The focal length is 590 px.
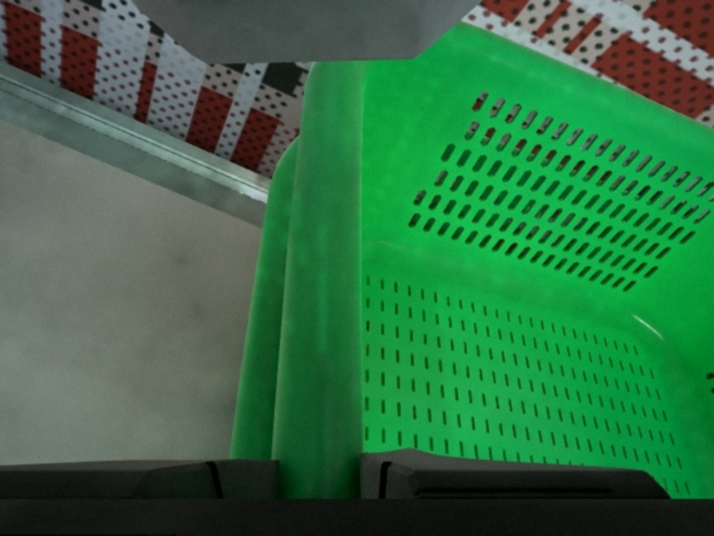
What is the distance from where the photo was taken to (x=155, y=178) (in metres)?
0.32

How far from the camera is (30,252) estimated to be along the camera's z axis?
0.25 m

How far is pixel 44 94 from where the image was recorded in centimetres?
31.5

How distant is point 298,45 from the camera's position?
0.166 ft

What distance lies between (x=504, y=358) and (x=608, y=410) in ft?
0.19

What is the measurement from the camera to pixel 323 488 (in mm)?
94

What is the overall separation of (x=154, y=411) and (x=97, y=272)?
0.223 ft

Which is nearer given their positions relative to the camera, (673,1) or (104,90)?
(673,1)

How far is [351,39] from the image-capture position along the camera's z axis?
50mm

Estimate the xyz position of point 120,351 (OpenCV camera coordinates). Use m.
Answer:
(-0.099, 0.035, 0.248)

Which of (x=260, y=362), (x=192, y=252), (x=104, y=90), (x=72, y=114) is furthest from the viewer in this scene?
(x=104, y=90)

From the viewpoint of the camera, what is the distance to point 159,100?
14.35 inches

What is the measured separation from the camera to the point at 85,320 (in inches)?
9.78

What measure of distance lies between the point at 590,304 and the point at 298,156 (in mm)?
213

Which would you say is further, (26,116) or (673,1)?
(26,116)

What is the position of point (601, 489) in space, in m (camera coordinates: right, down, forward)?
(0.019, 0.018, 0.047)

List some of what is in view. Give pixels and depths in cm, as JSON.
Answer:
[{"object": "green basket", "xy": [593, 395], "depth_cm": 27.3}]

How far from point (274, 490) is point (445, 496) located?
56 mm
